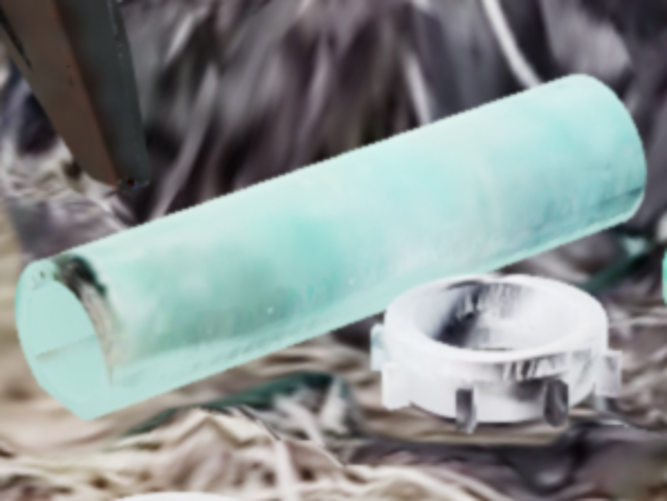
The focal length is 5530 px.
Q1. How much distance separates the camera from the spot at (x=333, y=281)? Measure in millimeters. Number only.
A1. 879

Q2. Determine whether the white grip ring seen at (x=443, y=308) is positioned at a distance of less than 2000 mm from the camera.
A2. Yes.

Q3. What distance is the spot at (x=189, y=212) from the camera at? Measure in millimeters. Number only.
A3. 877

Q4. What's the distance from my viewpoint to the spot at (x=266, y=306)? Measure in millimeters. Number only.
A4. 872

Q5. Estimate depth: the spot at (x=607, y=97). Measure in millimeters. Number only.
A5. 915

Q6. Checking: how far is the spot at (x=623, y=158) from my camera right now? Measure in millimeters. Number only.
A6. 912

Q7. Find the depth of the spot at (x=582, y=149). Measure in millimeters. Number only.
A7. 908

